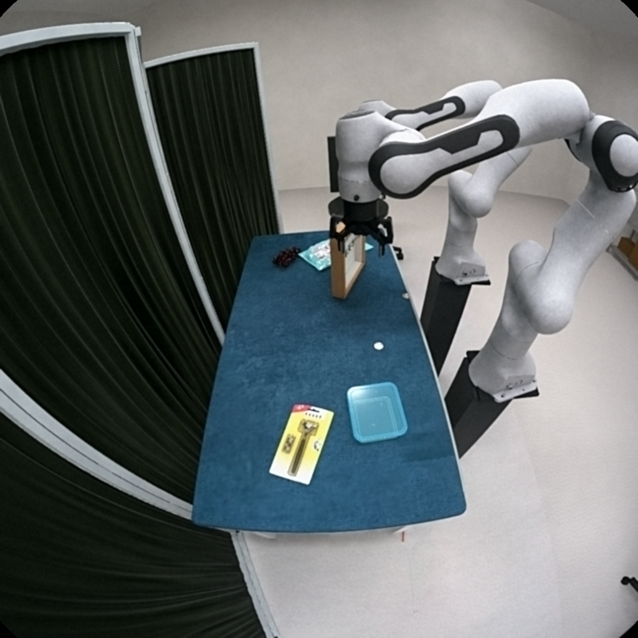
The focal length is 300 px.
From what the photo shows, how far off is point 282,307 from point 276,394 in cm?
34.3

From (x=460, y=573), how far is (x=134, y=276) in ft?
5.23

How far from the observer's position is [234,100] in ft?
3.49

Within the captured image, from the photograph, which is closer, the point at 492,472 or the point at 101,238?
the point at 101,238

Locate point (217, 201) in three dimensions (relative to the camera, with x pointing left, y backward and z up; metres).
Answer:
(0.486, -1.324, 0.564)

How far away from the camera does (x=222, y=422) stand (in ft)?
2.40

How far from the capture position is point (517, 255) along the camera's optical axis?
22.01 inches

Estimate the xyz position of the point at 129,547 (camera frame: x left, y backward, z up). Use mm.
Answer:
(374, -391, -451)

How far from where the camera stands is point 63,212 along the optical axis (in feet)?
1.16

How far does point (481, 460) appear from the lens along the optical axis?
125.3 cm

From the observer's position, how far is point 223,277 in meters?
1.59

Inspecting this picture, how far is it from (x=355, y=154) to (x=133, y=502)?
33.61 inches

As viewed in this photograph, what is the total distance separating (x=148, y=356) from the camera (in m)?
0.63

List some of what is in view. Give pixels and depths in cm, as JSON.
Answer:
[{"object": "yellow razor package", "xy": [308, 445], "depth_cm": 67.5}]

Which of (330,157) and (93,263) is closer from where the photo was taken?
(93,263)

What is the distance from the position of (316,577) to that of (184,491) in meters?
0.72

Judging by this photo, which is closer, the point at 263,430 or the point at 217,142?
the point at 263,430

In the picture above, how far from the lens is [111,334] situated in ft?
1.66
